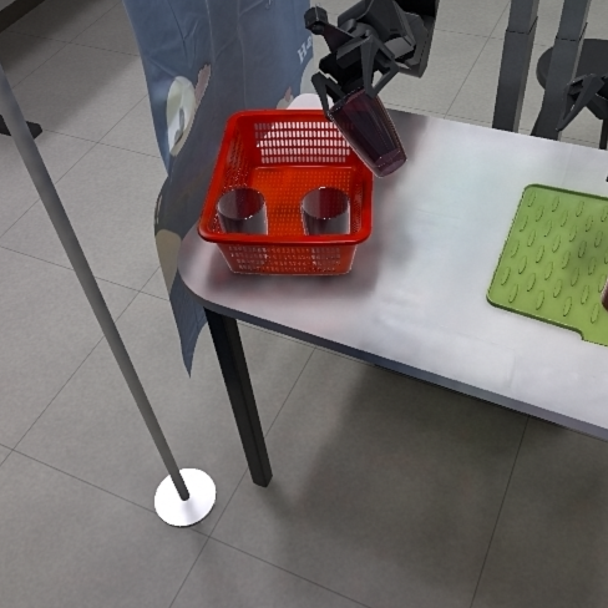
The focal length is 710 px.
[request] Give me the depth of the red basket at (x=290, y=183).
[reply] I'd estimate 1.31 metres.
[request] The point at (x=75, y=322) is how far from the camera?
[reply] Roughly 2.13 metres from the viewpoint.
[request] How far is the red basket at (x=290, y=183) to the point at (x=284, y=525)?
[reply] They're about 0.82 metres apart.
